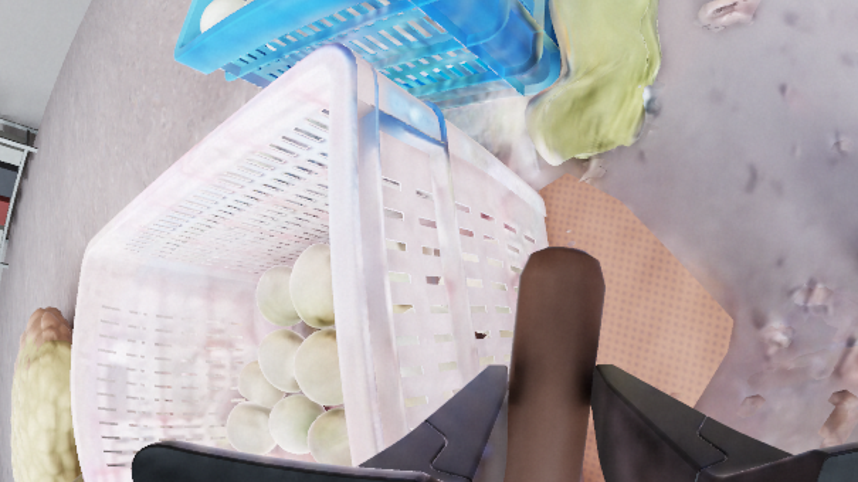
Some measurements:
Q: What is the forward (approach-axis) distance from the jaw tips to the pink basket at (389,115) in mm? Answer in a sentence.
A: I'd say 205 millimetres.
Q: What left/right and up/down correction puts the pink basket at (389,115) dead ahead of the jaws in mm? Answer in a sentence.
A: Jog 77 millimetres to the left and 62 millimetres up.
